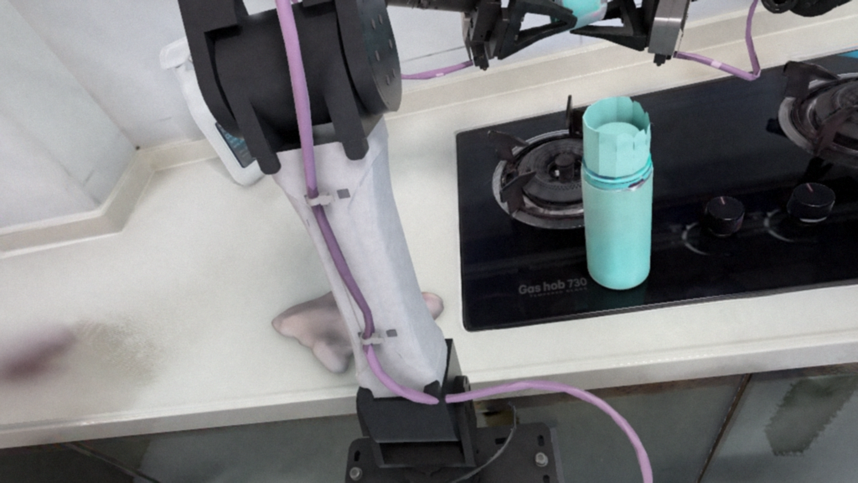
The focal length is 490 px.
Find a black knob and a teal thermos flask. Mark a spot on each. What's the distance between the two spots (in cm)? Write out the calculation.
Black knob: at (819, 199), depth ≈ 54.2 cm
Teal thermos flask: at (612, 224), depth ≈ 49.9 cm
Offset across the image ≈ 24.9 cm
Depth offset = 54.2 - 49.9 = 4.3 cm
Straight-line distance = √(offset across the image² + depth offset²) = √(24.9² + 4.3²) = 25.3 cm
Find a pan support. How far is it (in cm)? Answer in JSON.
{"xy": [798, 92], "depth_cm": 69.4}
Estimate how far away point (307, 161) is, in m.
0.251
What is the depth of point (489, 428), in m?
0.468
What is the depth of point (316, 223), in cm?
28.7
